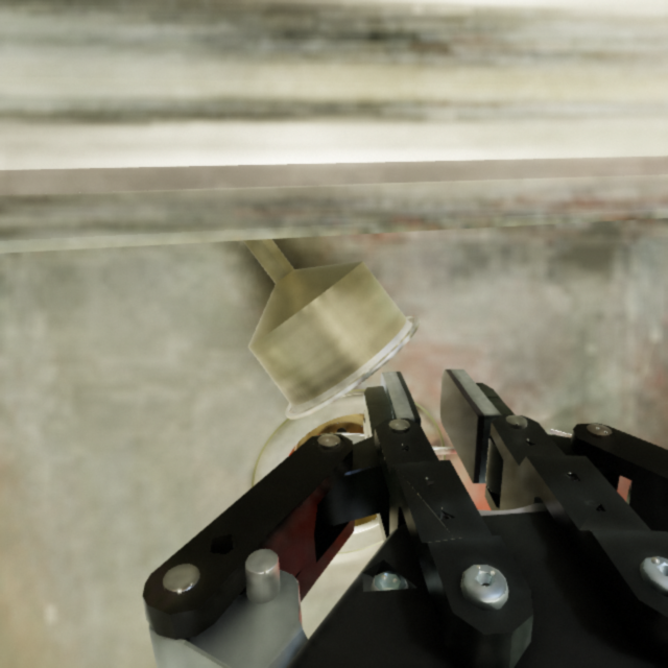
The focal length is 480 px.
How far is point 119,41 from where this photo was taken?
0.099ft

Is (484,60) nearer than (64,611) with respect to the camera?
Yes

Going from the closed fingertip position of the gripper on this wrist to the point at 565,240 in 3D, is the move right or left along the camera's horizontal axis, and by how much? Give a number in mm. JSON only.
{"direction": "right", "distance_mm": 89}

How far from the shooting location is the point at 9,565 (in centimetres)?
22.5

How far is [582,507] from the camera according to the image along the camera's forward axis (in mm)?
86

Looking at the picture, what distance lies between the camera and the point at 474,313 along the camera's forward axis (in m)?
0.255

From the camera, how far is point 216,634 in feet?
0.249

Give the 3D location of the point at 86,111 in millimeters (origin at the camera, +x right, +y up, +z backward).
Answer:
(-17, 16, -34)

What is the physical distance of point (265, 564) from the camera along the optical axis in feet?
0.268

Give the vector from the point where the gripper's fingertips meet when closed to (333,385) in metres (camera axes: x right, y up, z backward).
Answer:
(-0.030, 0.004, -0.008)

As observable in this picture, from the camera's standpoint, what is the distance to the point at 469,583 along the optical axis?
66 mm

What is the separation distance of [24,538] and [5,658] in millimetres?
54

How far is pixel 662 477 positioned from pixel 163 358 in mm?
191

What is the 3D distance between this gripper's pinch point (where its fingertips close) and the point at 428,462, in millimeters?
71

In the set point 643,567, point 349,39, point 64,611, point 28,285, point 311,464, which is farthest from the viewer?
point 64,611

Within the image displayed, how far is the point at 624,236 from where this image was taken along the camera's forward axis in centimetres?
25.3

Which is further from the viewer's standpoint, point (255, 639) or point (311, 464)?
point (311, 464)

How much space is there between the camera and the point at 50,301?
0.657ft

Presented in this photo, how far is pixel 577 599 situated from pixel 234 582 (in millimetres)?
55

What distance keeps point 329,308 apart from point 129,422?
0.403 ft

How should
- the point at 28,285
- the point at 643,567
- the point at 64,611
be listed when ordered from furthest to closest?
1. the point at 64,611
2. the point at 28,285
3. the point at 643,567

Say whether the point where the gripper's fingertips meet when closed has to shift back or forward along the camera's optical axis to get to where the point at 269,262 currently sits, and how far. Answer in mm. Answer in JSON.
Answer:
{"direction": "forward", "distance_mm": 26}

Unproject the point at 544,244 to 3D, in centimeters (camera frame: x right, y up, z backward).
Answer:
(10.8, 4.6, -24.8)

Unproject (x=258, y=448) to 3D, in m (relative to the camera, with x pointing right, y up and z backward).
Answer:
(-0.041, -0.062, -0.262)

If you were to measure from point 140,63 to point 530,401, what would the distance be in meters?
0.289

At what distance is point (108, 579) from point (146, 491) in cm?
6.0

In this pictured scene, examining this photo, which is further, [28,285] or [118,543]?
[118,543]
